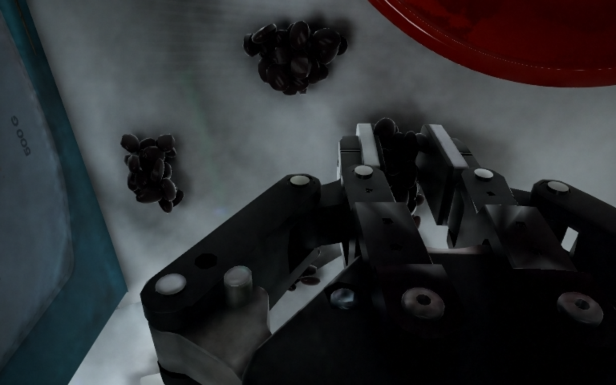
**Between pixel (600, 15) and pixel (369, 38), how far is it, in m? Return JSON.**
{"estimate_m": 0.073}

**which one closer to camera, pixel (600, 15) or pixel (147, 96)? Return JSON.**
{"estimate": "pixel (600, 15)"}

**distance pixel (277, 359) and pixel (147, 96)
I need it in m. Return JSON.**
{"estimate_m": 0.134}

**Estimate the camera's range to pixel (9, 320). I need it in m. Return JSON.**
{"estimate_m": 0.135}

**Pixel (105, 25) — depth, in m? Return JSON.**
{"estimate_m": 0.162}

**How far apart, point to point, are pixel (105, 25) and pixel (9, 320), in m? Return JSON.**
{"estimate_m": 0.108}

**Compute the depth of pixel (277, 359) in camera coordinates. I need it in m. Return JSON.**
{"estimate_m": 0.072}

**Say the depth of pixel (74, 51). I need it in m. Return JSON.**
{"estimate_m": 0.166}

